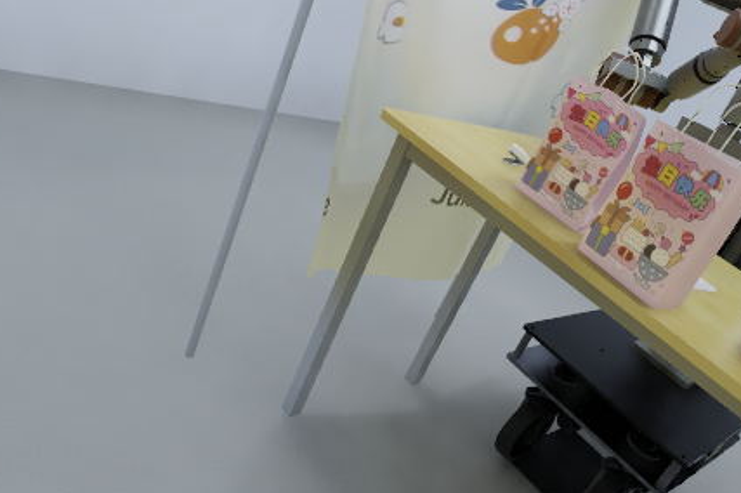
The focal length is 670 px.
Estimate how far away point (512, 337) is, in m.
2.370
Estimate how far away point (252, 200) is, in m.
2.435
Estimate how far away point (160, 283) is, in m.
1.781
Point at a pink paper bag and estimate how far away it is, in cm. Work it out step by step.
Position in the image: (691, 183)
Endpoints: (636, 154), (737, 222)
Span in the image = √((737 − 636)² + (222 − 154)²) = 122 px
True span ≈ 16.4 cm
Depth = focal length × true span / span in the image = 670 × 16.4 / 122 = 90.1 cm
